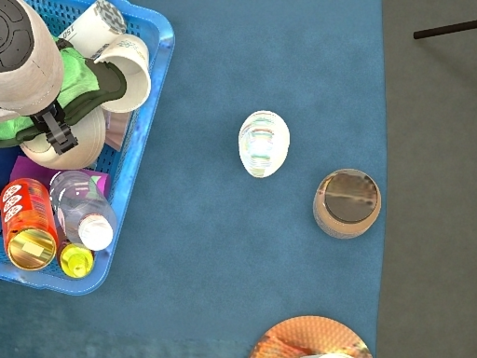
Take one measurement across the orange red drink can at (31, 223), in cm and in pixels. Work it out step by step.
Real span ≈ 5.8 cm
Opposite edges: (2, 228), (53, 220)
Apparent span = √((53 − 2)² + (228 − 220)²) = 52 px
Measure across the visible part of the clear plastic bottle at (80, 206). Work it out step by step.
Real span ≈ 5.7 cm
Opposite edges: (58, 219), (103, 194)
Apparent span = √((103 − 58)² + (219 − 194)²) = 51 px
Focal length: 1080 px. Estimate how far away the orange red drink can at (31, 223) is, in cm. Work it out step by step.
Depth = focal length × real span / apparent span = 1080 × 5.8 / 52 = 120.5 cm
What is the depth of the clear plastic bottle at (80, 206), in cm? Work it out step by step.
Depth = focal length × real span / apparent span = 1080 × 5.7 / 51 = 120.7 cm
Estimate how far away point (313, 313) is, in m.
1.340
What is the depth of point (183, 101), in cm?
139.0
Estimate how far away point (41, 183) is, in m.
1.350
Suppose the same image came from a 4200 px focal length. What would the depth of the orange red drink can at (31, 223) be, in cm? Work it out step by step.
Depth = focal length × real span / apparent span = 4200 × 5.8 / 52 = 468.5 cm
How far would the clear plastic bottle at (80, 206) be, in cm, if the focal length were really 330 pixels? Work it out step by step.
Depth = focal length × real span / apparent span = 330 × 5.7 / 51 = 36.9 cm
